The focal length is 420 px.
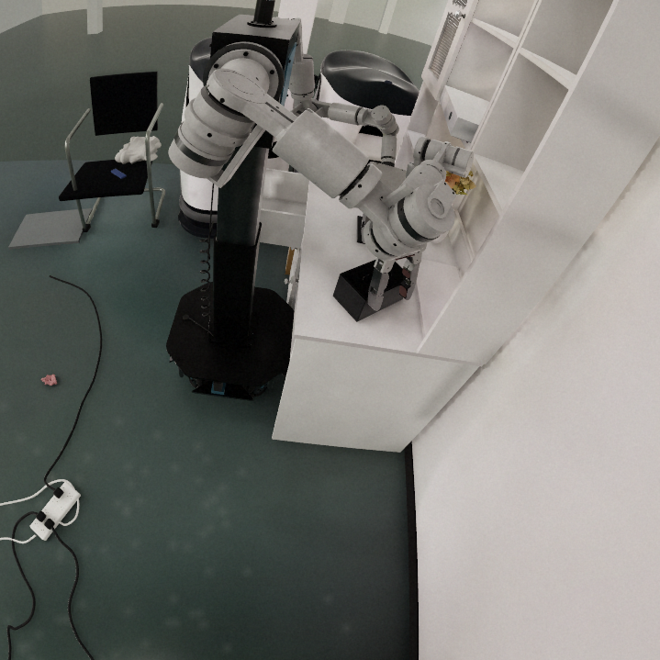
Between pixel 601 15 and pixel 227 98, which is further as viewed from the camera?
pixel 601 15

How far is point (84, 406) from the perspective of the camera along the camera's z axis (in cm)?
161.2

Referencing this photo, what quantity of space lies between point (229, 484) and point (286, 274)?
123.9 centimetres

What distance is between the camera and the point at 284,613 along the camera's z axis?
4.222ft

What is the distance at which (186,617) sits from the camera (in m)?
1.20

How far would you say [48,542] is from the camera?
1214 millimetres

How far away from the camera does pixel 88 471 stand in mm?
1444

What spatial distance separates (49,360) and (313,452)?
1.36 metres

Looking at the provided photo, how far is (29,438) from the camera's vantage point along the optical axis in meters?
1.45

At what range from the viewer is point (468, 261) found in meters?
1.44

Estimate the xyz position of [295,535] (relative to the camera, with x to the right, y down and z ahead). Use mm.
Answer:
(-137, 807, 1492)

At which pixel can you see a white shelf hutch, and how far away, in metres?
[577,118], 0.617 metres

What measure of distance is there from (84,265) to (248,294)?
1322 millimetres

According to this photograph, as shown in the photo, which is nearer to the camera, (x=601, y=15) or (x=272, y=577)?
(x=601, y=15)

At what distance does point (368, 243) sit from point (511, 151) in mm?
587

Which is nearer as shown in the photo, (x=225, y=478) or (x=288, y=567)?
(x=288, y=567)

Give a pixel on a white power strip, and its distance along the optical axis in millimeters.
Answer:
(64, 495), 1328 millimeters

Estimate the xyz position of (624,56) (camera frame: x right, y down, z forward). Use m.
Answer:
(0.520, -0.500, 0.498)

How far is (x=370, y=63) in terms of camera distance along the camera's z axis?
205.6 cm
